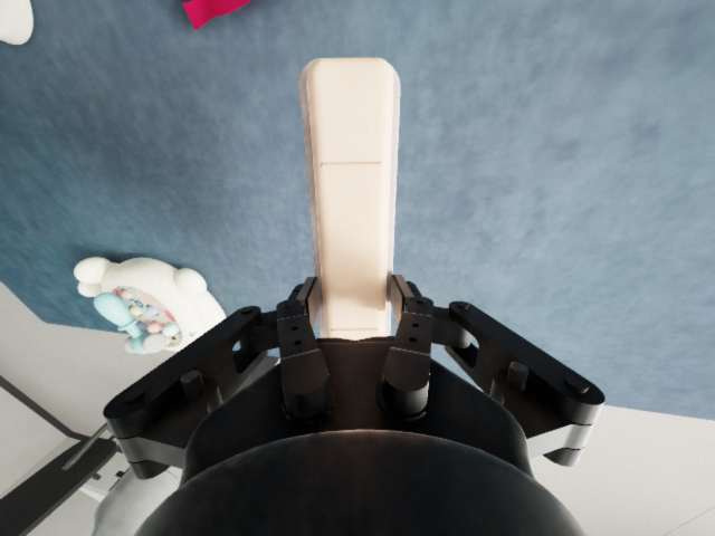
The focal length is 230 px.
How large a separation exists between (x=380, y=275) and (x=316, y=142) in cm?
7.9

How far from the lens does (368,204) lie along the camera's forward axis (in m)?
0.124

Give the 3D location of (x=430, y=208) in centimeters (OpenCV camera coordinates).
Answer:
(8.2, -6.7, 25.6)

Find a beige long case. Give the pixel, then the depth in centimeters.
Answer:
[348, 137], 11.3 centimeters

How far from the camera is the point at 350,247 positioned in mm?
131

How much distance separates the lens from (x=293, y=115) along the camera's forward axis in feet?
0.792

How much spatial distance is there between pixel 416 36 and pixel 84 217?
558 mm

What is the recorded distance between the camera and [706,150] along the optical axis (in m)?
0.186

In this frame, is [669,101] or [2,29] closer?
[669,101]

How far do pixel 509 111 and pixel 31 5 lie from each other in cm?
50.5

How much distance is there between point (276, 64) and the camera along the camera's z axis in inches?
8.76

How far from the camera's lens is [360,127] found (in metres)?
0.112

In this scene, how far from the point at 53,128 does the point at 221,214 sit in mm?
256

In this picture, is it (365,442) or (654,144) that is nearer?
(365,442)

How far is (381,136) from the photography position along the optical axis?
11.3 cm

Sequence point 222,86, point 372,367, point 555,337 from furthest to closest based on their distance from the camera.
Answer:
point 555,337 → point 222,86 → point 372,367

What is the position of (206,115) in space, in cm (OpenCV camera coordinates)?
(-17.2, -17.4, 26.1)

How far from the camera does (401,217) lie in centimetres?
26.8
